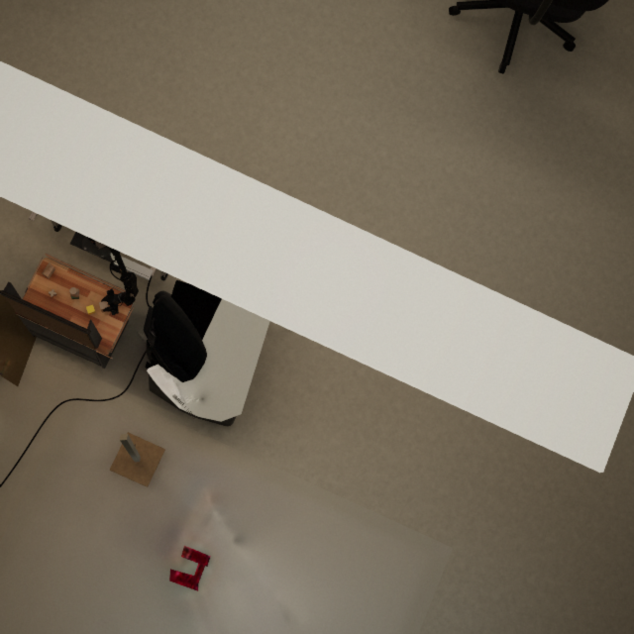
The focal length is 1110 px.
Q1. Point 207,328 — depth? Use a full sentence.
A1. Seen from the camera, point 207,328 lies at a depth of 4.49 meters.

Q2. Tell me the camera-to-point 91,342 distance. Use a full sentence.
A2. The distance from the camera to point 91,342 is 4.23 meters.

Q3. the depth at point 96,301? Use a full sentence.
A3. Along the camera's viewing axis, point 96,301 is 4.40 meters out.

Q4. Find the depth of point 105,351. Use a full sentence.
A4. Point 105,351 appears at a camera distance of 4.37 meters.

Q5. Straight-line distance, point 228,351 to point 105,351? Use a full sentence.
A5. As the crow flies, point 228,351 to point 105,351 is 0.49 meters.

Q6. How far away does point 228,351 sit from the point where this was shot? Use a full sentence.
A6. The distance between the lens and point 228,351 is 4.48 meters.

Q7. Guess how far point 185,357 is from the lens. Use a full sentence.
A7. Point 185,357 is at a depth of 4.36 meters.

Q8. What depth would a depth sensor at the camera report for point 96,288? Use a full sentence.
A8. Relative to the camera, point 96,288 sits at a depth of 4.41 meters.

